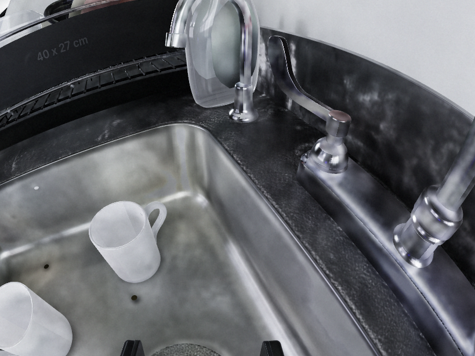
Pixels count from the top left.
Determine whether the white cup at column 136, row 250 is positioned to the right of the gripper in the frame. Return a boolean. False
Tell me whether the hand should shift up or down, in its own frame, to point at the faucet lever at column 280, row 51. For pointing at the faucet lever at column 280, row 51, the required vertical shift in gripper coordinates is up.
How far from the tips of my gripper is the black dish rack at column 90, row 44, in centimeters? Distance is 33.9 centimeters.
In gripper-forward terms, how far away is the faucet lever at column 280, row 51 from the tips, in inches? Close to 5.4 inches.
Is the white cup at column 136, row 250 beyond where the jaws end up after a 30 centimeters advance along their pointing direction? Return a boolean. False
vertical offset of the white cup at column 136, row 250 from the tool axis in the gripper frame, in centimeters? The TCP, moving up or down in the gripper's own frame to center on the white cup at column 136, row 250, needs to go 2.1 centimeters down.
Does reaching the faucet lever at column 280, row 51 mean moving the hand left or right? The faucet lever at column 280, row 51? right.
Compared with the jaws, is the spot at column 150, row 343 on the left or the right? From what I can see, left.
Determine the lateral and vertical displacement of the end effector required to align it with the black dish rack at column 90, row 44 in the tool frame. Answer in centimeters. Move the gripper 14.5 centimeters left and 22.5 centimeters up.
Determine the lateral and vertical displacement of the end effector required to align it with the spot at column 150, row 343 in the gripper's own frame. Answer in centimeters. In the gripper's frame, pointing the fingers straight at the spot at column 150, row 343 calls for a shift of 6.1 centimeters left and 12.7 centimeters down.
